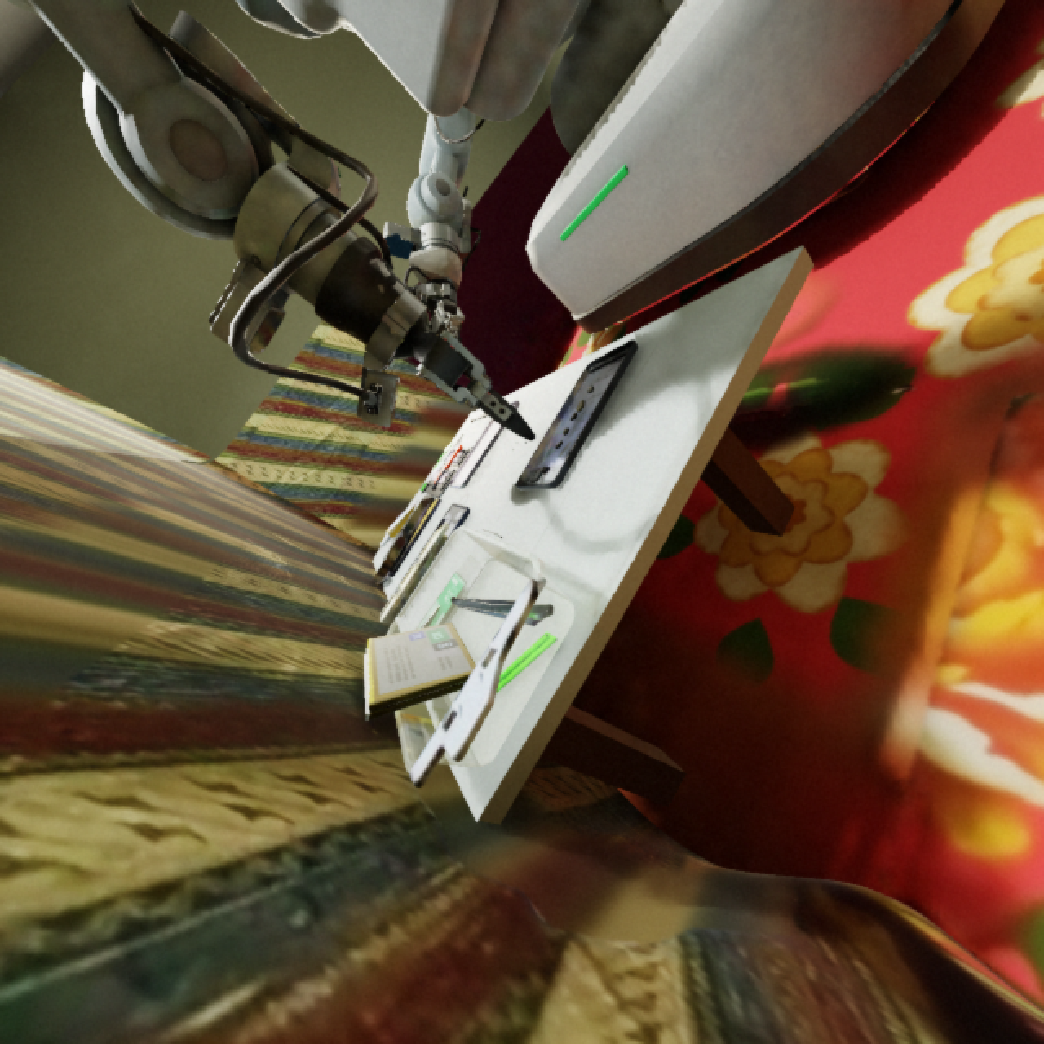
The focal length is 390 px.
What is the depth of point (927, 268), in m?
0.352
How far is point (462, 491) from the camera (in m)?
0.543
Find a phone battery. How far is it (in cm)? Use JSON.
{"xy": [431, 663], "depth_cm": 25.6}
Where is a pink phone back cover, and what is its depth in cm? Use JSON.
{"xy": [460, 475], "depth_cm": 59.3}
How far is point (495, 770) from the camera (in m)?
0.195
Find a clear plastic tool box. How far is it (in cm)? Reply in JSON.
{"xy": [508, 571], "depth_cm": 30.0}
